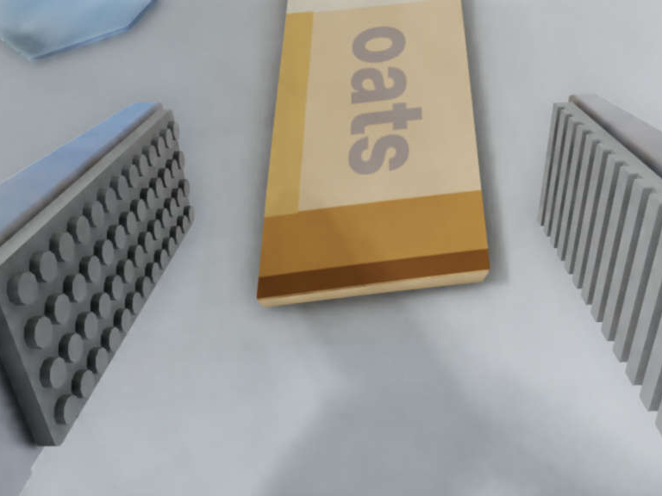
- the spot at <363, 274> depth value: 120mm
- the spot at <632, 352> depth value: 66mm
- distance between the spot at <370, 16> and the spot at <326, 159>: 40mm
